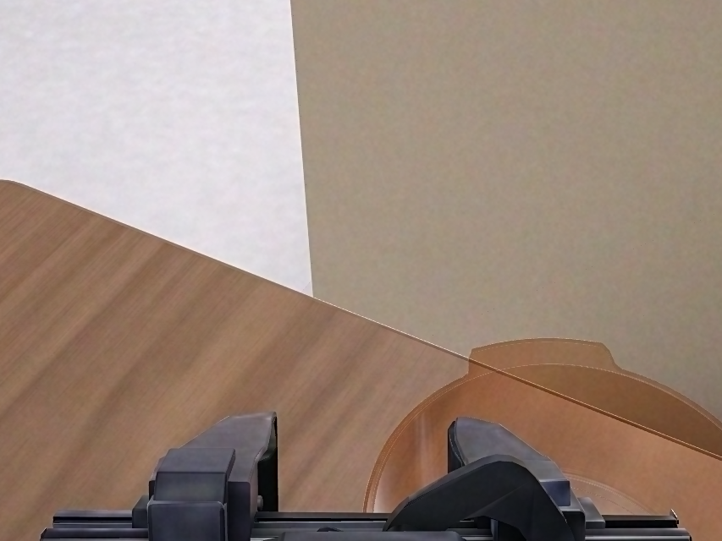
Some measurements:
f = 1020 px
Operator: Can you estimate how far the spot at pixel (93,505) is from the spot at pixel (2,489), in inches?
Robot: approx 1.0 in
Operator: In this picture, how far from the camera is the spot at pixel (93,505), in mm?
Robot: Approximately 253 mm.
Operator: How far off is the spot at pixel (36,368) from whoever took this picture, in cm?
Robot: Maybe 28.3 cm.
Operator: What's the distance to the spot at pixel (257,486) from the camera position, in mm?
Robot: That's 167 mm.
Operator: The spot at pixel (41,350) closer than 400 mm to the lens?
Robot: Yep.
